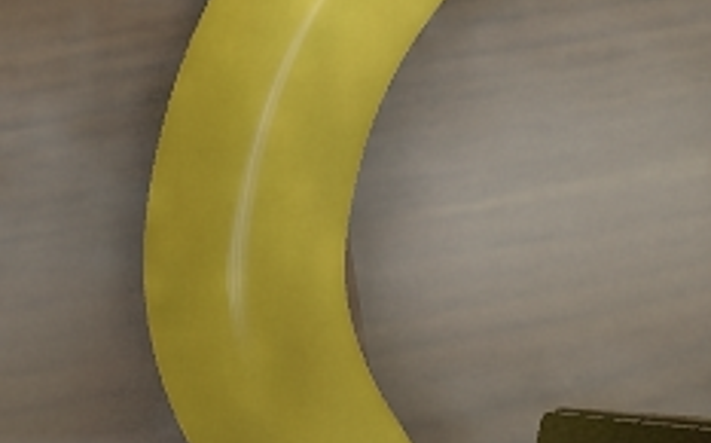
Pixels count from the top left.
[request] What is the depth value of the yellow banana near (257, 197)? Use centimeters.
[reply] 16.2
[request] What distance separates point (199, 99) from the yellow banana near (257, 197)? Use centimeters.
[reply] 2.1
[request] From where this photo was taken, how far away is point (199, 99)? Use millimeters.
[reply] 167
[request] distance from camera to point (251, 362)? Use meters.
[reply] 0.163
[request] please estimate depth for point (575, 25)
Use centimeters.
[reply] 20.0
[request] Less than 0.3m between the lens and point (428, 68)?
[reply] yes
